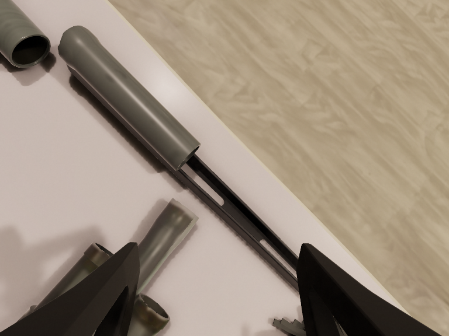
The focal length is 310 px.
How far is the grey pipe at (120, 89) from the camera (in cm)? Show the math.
Real span: about 12.1 cm
Endpoints: (63, 32), (189, 158)
Span in pixels = sqrt((189 - 63)^2 + (158 - 32)^2) = 178 px
Distance from the camera = focal length * real span / span in pixels = 310 * 12.1 / 178 = 21.1 cm
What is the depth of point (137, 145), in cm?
24.0
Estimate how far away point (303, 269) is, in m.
0.11
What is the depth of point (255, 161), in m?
0.25
